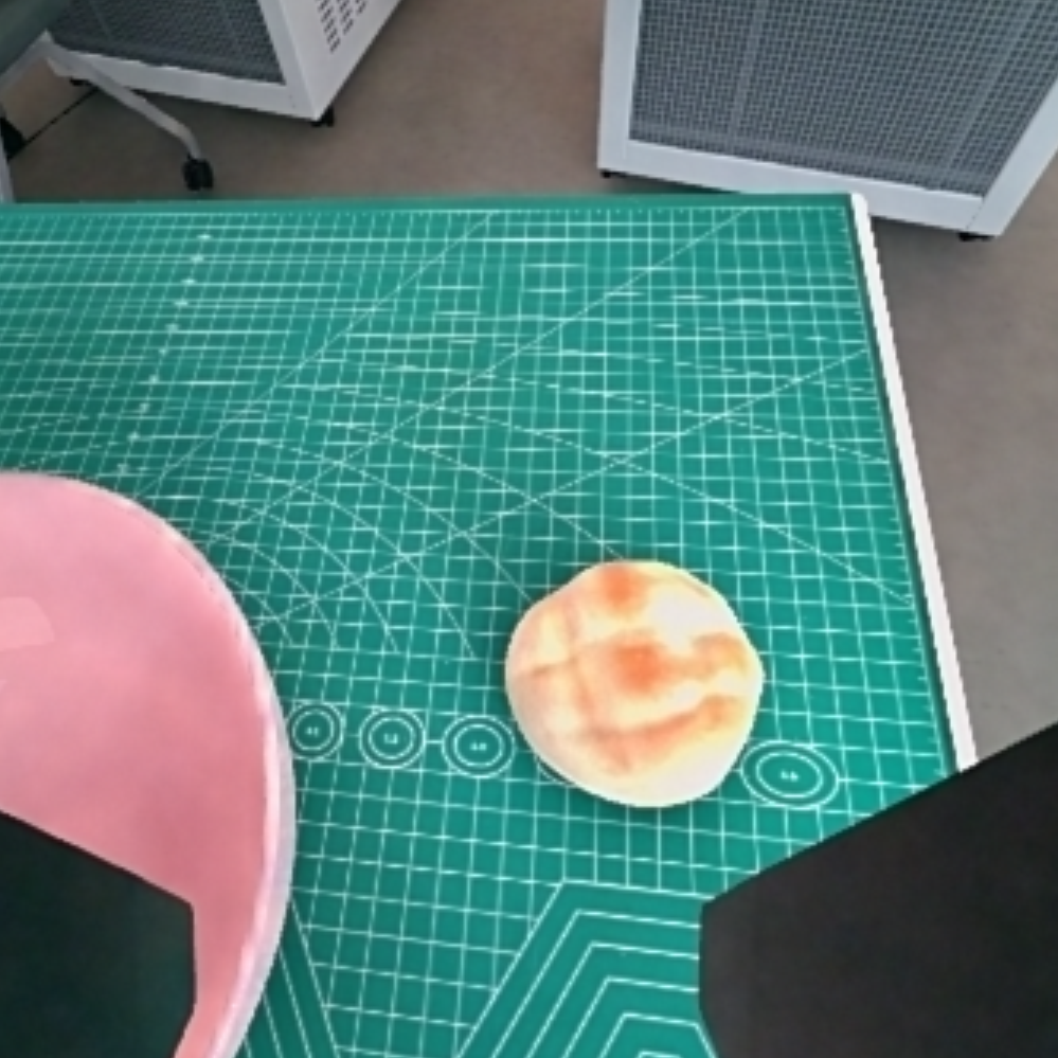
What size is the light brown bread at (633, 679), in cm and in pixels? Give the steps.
Physical span: about 7.4 cm
Opposite edges: (529, 610), (739, 750)
Span in pixels = sqrt((739 - 529)^2 + (750 - 610)^2) = 252 px
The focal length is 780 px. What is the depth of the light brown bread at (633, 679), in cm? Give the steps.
Depth = focal length * physical span / span in pixels = 780 * 7.4 / 252 = 22.9 cm
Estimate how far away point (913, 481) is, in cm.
29.8
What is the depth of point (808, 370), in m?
0.33
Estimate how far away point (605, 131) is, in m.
1.30
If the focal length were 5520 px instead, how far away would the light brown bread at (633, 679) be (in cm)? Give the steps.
Depth = focal length * physical span / span in pixels = 5520 * 7.4 / 252 = 162.1 cm
